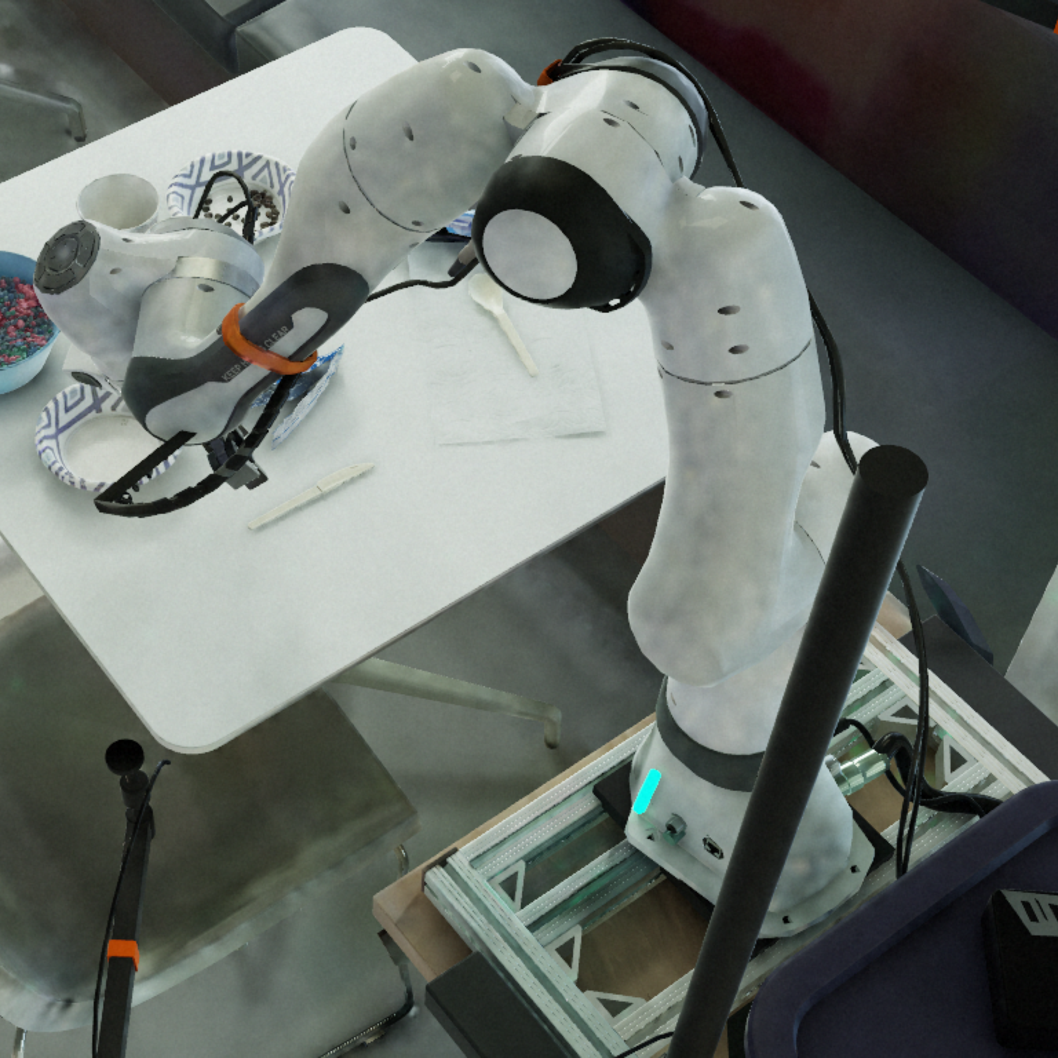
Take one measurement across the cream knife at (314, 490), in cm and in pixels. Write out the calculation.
Physical span ≈ 14.2 cm
Opposite edges: (247, 527), (366, 462)
Span in the image = √((366 − 247)² + (527 − 462)²) = 136 px
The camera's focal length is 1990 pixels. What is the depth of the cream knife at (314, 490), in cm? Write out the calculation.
Distance = focal length × physical span ÷ span in the image = 1990 × 14.2 ÷ 136 = 207.8 cm
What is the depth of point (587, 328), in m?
2.135
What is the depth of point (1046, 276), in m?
2.450
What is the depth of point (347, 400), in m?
2.068
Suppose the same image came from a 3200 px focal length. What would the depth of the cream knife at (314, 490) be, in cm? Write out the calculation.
Distance = focal length × physical span ÷ span in the image = 3200 × 14.2 ÷ 136 = 334.1 cm
